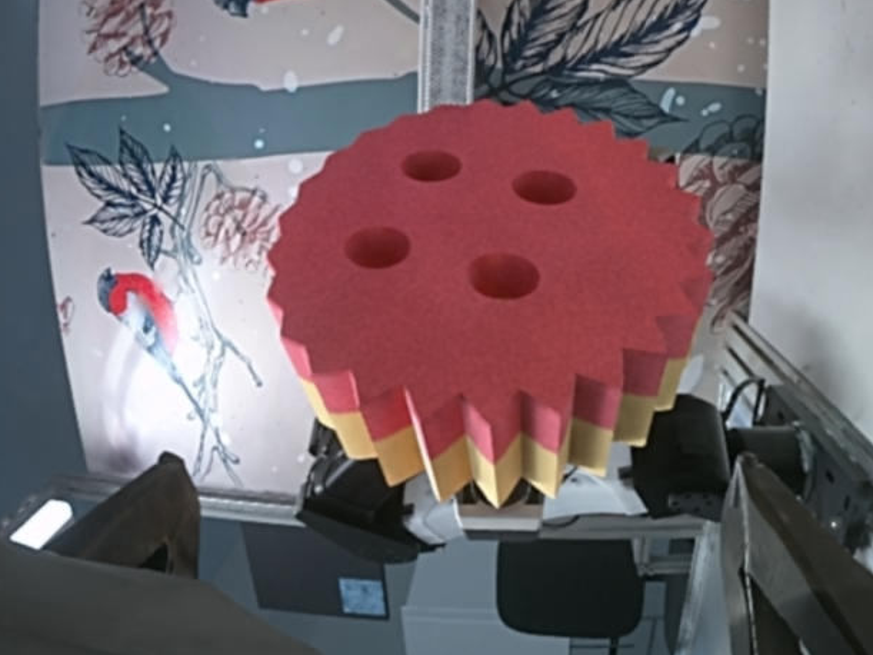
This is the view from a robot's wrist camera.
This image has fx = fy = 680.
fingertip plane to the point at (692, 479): 238 mm.
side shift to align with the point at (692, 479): Right by 133 mm.
